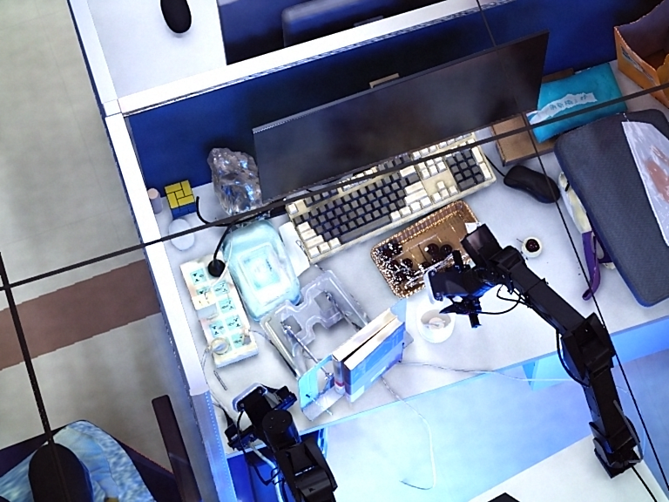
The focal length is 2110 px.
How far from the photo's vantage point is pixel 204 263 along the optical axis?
14.637ft

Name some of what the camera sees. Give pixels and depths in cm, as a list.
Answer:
- yellow blue cube (182, 205): 448.7 cm
- book (389, 343): 422.6 cm
- dark grey pouch (604, 166): 444.8 cm
- bookend (342, 307): 442.1 cm
- black computer monitor (368, 118): 416.4 cm
- black computer mouse (526, 179): 450.6 cm

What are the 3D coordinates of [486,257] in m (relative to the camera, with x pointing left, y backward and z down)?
(-0.299, -4.153, 0.013)

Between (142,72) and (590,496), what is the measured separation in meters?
1.350

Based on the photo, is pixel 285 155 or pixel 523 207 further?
pixel 523 207

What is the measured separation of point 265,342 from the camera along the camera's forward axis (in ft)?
14.532

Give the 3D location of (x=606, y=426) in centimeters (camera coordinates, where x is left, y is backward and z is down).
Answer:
(-53.4, -414.4, 34.4)

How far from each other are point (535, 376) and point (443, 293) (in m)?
0.877

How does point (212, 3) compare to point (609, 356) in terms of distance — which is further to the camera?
point (212, 3)

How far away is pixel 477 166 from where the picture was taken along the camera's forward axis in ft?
14.843

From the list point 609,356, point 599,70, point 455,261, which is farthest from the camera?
point 599,70

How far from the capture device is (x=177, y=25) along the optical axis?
4.671m

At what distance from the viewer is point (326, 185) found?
4.557 m

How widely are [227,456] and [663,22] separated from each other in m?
1.310

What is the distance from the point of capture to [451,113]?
428.7 cm

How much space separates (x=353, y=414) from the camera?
4369mm

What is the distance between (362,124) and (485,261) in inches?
14.38

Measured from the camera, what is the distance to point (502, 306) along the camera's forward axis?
4.448m
